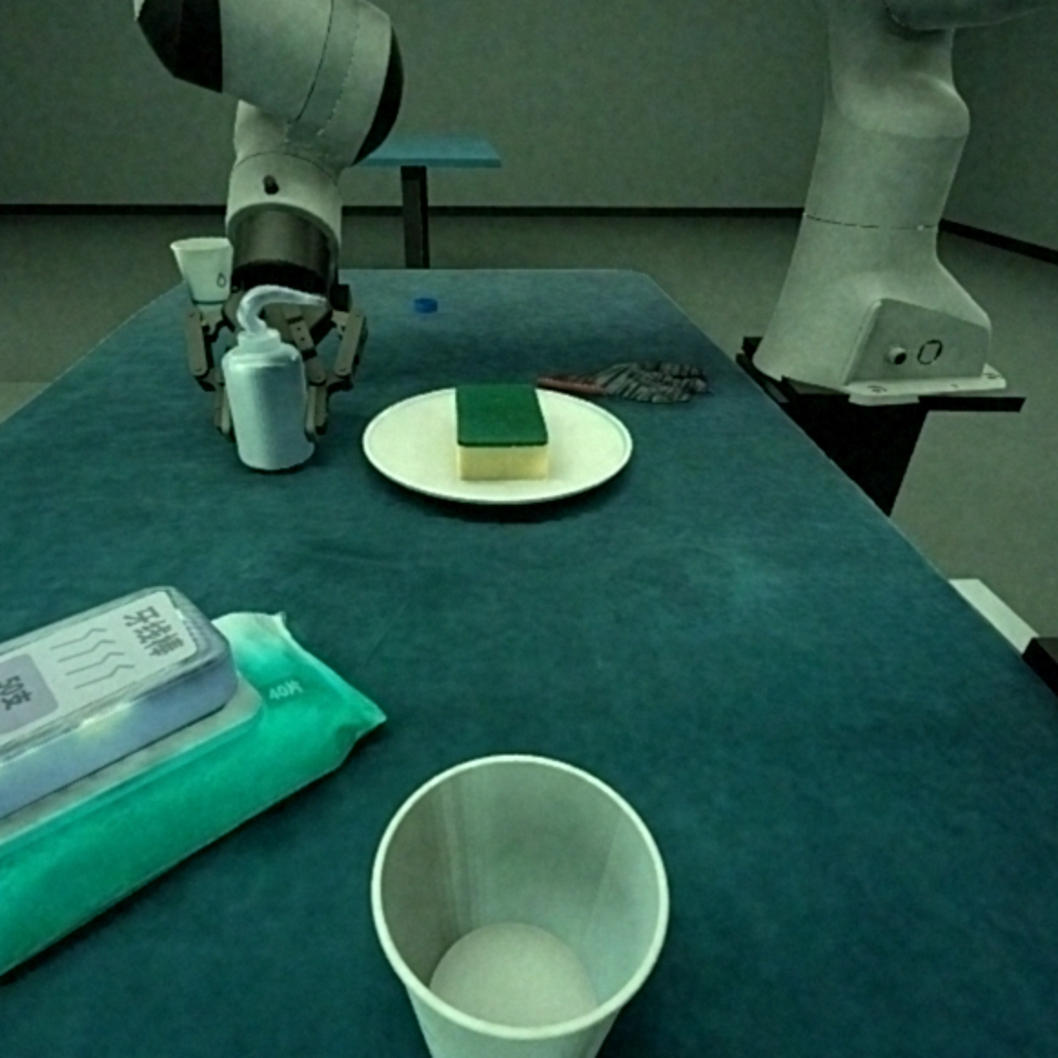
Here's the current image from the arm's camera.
The width of the white bottle seen at <254, 394> is 5.2 cm.
The physical length of the white bottle seen at <254, 394> comes to roughly 8.2 cm.
From the white plate seen at <598, 439> to the plastic box seen at <4, 800> it is 43.8 cm.
From the white bottle seen at <254, 394> to the white paper cup seen at <494, 935> it is 37.5 cm.
Comparing the plastic box seen at <4, 800> and the white plate, the more distant object is the white plate.
The distance from the camera to the white paper cup seen at <494, 935> is 23.8 cm.
